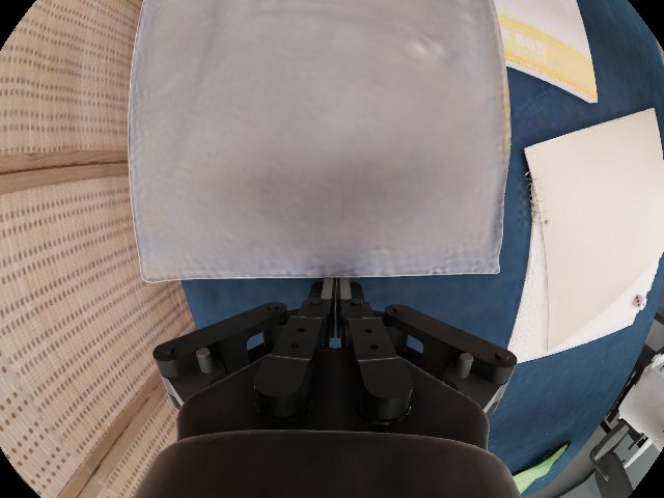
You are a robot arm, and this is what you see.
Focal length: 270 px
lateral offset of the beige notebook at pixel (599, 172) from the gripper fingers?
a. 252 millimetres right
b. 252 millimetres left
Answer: a. 252 millimetres right
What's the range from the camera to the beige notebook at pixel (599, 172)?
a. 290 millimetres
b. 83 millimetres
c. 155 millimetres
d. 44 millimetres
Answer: c. 155 millimetres
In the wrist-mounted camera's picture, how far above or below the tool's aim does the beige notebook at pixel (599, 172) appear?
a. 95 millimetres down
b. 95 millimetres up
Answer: b. 95 millimetres up
